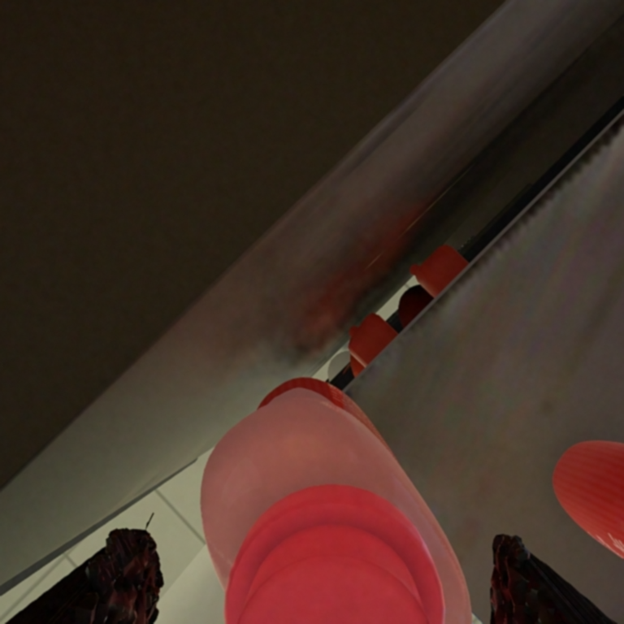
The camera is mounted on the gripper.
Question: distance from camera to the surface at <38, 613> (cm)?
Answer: 6.7 centimeters

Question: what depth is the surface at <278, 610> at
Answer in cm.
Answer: 8.1 centimeters

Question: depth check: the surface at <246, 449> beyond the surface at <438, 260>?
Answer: No

